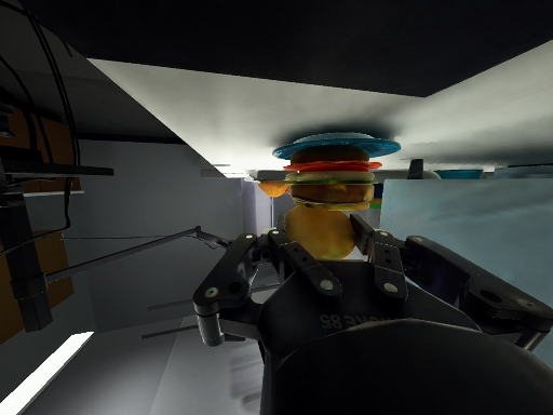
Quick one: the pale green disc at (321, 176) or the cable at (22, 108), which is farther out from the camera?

cable

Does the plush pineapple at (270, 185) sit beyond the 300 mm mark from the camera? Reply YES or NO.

YES.

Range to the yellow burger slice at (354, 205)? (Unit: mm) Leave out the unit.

114

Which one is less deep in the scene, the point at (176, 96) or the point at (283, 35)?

point at (283, 35)

